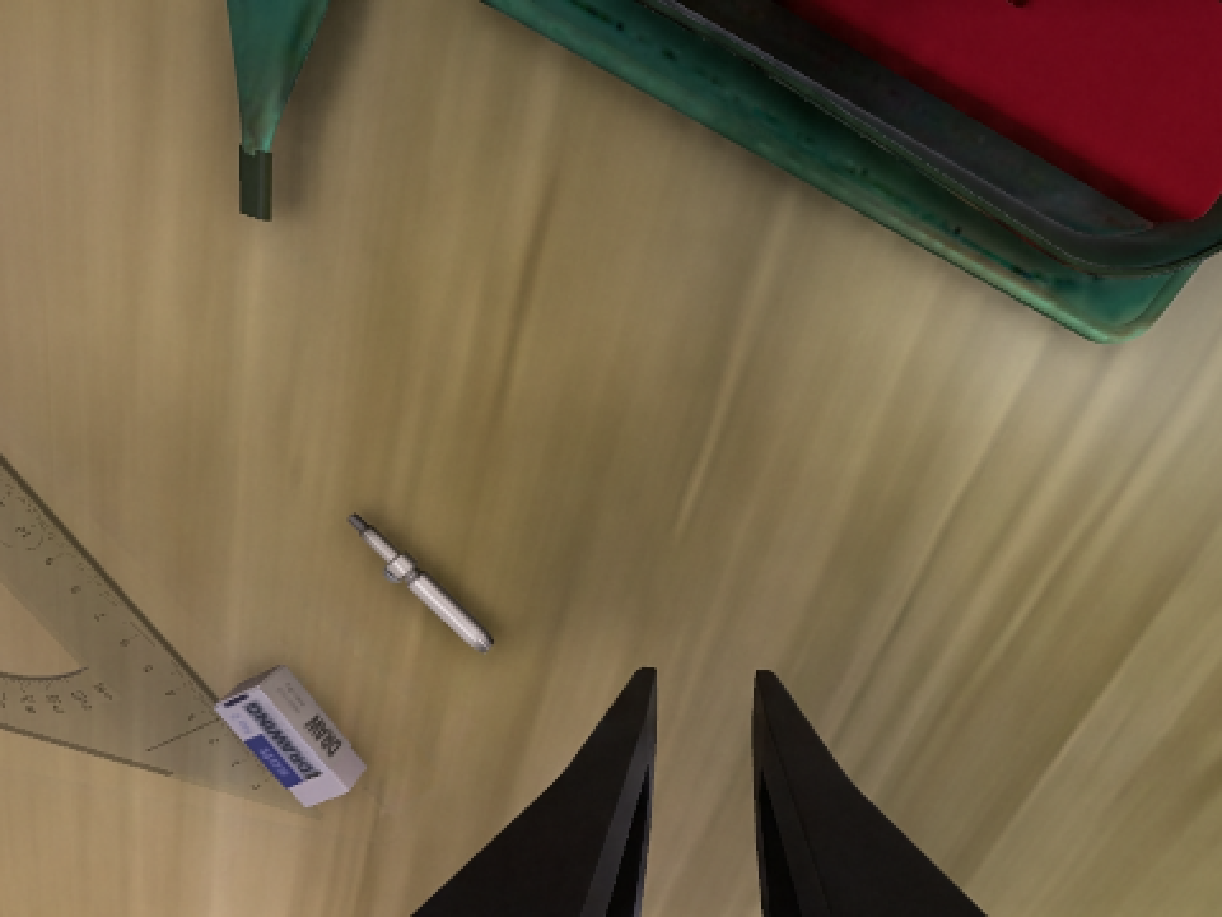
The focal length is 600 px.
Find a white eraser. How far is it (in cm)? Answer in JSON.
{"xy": [296, 760], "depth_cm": 17.8}
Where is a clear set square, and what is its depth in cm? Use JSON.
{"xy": [26, 546], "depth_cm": 16.9}
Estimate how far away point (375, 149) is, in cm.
13.1
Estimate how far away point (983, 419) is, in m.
0.141
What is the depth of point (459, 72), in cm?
12.5
